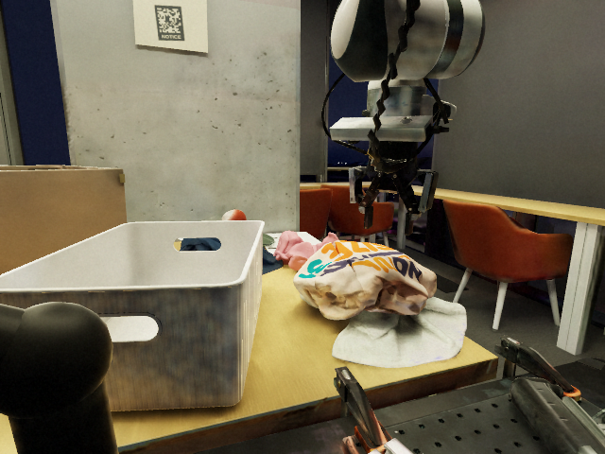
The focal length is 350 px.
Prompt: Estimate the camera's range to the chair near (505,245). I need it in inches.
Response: 76.6 inches

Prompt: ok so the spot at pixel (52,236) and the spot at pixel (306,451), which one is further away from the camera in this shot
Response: the spot at pixel (52,236)

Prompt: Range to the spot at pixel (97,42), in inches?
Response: 40.9 inches

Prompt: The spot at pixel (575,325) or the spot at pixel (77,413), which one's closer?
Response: the spot at pixel (77,413)

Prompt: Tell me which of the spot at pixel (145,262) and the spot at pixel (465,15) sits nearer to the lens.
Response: the spot at pixel (465,15)

